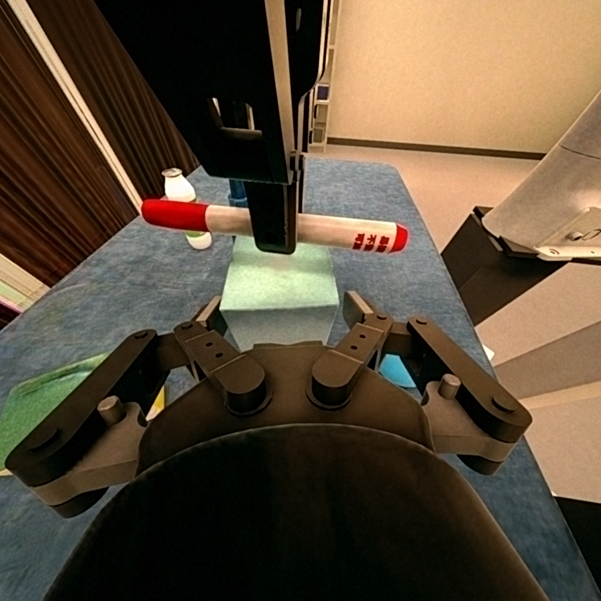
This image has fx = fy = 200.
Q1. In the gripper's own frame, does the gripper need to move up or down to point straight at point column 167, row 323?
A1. Down

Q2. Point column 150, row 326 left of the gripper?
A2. Yes

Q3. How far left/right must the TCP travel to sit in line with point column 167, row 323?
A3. 6.2 in to the left

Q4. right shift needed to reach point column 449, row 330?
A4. Yes

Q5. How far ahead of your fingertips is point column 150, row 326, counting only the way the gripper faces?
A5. ~3.7 in

